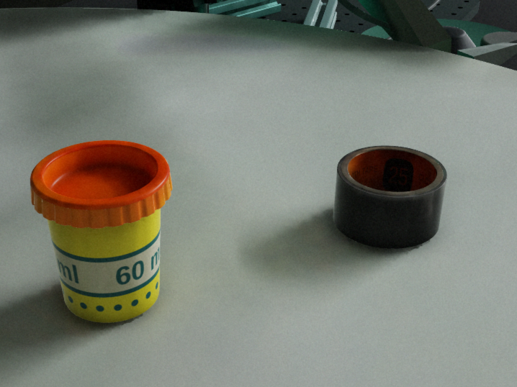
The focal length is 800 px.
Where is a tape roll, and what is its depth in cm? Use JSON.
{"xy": [382, 193], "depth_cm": 32.6}
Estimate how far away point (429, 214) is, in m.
0.33
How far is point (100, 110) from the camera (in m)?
0.47
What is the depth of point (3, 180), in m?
0.40
